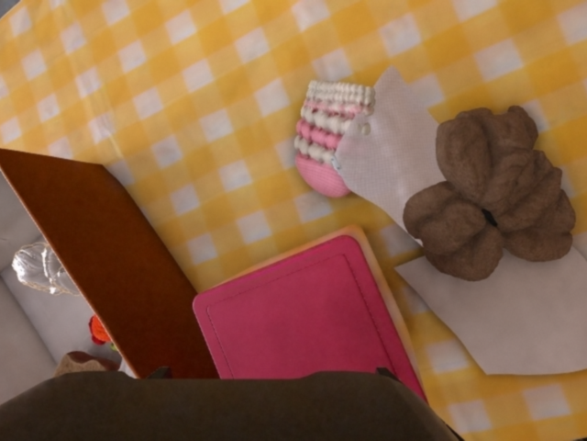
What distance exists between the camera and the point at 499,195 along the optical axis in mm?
215

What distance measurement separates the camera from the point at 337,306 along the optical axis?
7.22 inches

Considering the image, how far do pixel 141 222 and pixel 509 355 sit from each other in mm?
358

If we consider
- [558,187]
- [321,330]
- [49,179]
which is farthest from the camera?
[49,179]

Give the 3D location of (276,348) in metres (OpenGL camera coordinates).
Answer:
(-0.011, -0.079, -0.193)

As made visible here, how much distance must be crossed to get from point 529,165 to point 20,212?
1.476ft

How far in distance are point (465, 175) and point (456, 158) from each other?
0.53 inches

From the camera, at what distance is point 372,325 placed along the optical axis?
179mm

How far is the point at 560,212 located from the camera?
0.765ft

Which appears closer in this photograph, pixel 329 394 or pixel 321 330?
pixel 329 394

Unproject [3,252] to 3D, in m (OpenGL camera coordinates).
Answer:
(-0.331, -0.036, -0.356)

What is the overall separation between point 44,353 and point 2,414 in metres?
0.463

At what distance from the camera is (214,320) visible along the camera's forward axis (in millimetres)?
203

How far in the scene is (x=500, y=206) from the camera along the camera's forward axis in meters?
0.218

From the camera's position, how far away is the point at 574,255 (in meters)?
0.247

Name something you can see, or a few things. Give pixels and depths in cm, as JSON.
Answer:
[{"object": "brown hair accessory", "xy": [486, 169], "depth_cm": 21.8}]

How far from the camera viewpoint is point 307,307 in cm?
18.8
